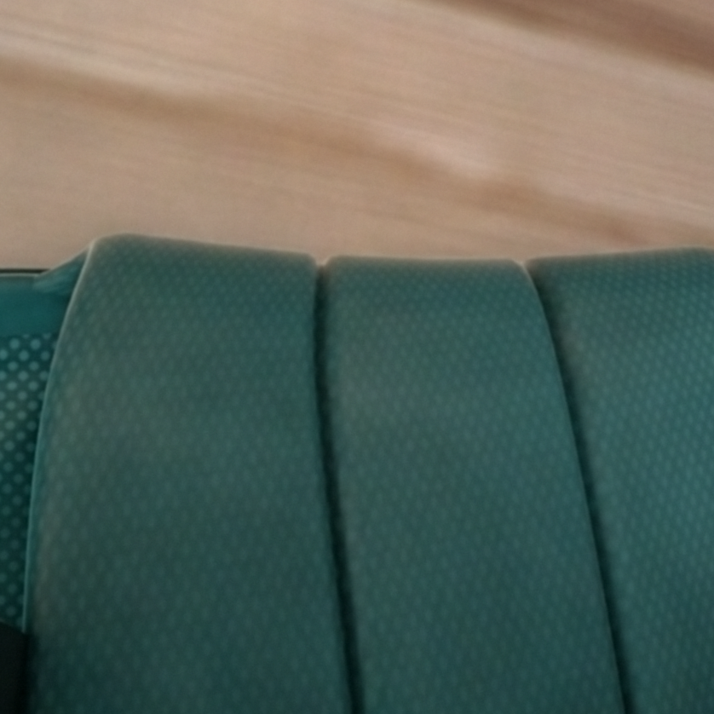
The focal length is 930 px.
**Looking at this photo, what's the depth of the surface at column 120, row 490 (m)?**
about 0.074 m

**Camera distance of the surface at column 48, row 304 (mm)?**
about 105 mm

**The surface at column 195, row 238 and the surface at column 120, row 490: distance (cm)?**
about 10.1 cm

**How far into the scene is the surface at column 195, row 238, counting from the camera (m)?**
about 0.169 m

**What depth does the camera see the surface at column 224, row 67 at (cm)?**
about 17.8 cm

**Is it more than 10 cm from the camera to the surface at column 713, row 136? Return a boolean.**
true

